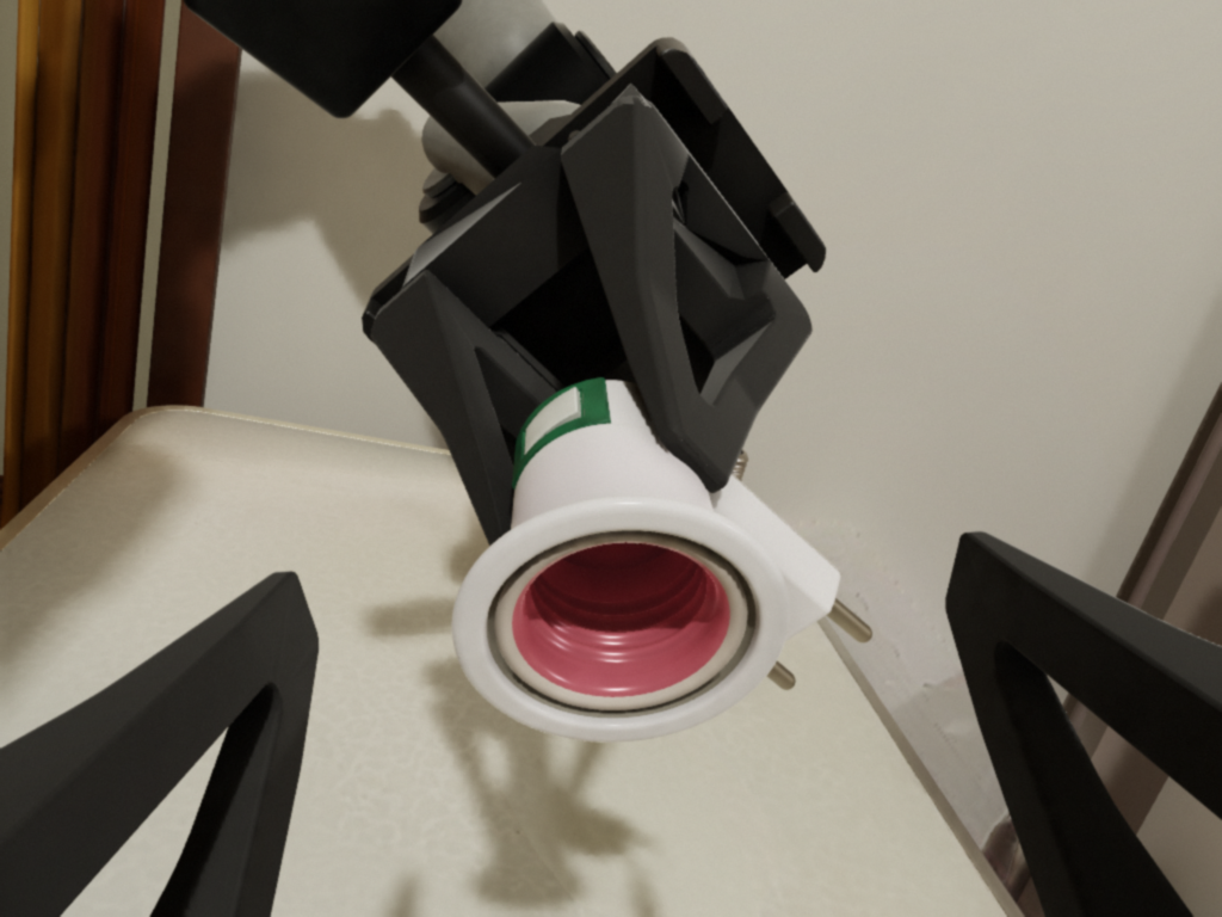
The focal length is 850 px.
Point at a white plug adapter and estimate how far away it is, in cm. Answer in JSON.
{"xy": [692, 623], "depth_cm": 13.0}
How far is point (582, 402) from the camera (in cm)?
14.1
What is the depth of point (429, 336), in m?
0.18
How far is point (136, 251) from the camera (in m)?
0.78
